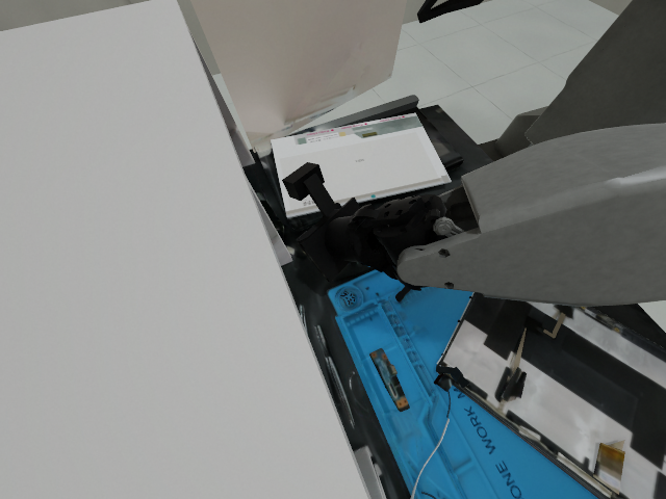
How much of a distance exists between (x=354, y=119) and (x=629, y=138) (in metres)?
0.445

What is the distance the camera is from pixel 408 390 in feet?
1.034

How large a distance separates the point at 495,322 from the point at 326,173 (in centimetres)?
38.0

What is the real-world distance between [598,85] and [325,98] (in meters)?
0.519

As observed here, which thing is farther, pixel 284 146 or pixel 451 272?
pixel 284 146

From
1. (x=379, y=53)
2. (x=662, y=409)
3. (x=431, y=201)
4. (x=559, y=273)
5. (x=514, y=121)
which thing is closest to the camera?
(x=559, y=273)

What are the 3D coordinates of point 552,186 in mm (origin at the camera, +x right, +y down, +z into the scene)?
(122, -35, 128)

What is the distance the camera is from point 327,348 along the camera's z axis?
1.102 feet

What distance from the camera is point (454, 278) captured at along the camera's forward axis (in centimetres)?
16.5

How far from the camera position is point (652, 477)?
0.274 meters

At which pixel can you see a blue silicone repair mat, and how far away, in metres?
[427, 330], 0.347 metres

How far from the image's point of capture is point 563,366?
1.058 feet

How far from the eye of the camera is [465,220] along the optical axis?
0.221m

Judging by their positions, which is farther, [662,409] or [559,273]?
[662,409]

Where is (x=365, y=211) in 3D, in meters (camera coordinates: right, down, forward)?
(0.030, -0.035, 0.211)

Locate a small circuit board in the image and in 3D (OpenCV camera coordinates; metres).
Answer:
[400,401], at (0.090, 0.205, 0.308)

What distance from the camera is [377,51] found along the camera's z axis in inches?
20.40

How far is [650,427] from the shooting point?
0.293m

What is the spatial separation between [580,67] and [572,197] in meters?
0.574
